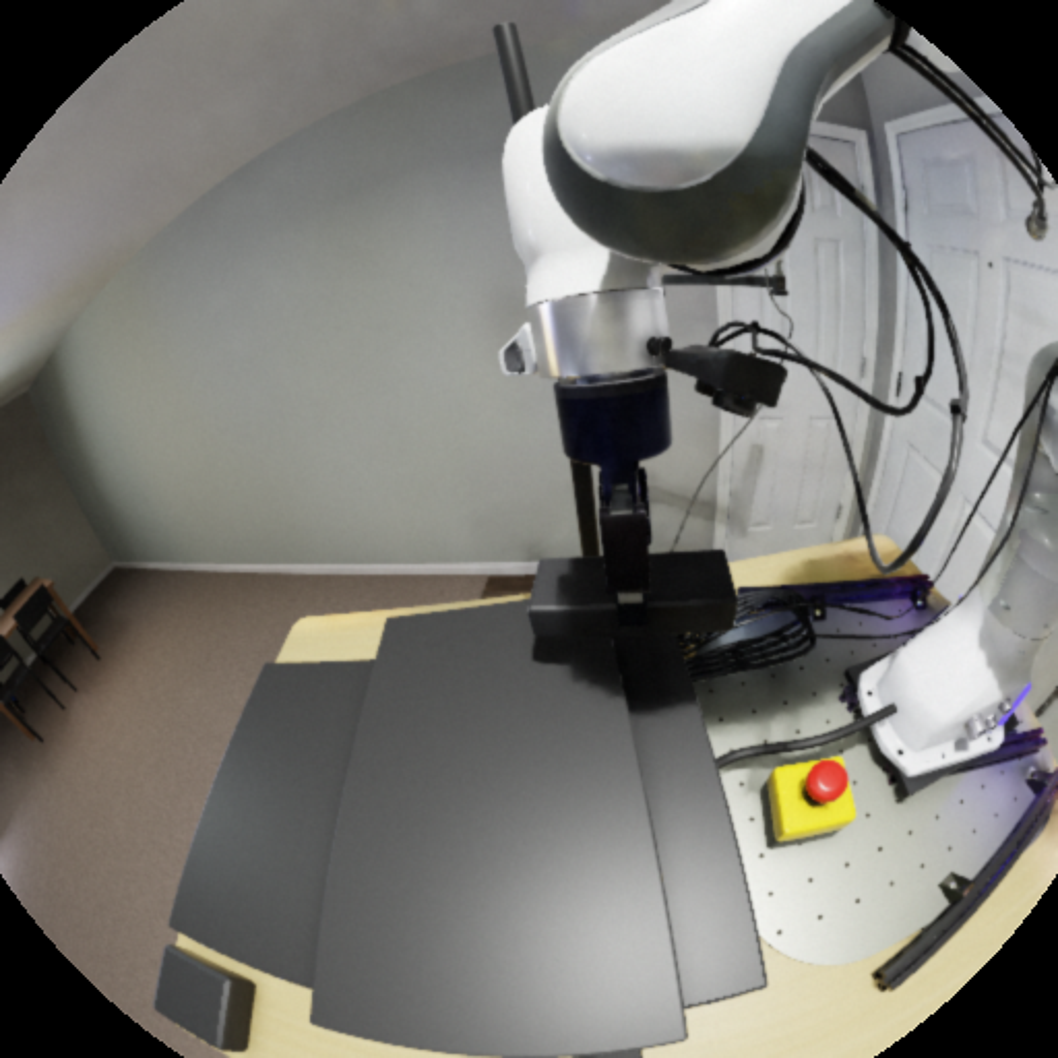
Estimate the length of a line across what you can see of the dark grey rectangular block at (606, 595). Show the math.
Actual size: about 15.7 cm
Edge pixels: (529, 600), (735, 589)
Apparent size = sqrt((735 - 529)^2 + (600 - 589)^2) = 206 px
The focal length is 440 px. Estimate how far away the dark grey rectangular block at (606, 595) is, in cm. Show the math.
Distance from the camera = focal length * actual size / apparent size = 440 * 15.7 / 206 = 33.5 cm
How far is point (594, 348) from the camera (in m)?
0.223
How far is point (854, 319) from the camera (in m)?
1.288
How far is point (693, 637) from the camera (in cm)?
50.1
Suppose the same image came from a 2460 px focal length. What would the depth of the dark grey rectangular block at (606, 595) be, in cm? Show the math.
Distance from the camera = focal length * actual size / apparent size = 2460 * 15.7 / 206 = 187.5 cm
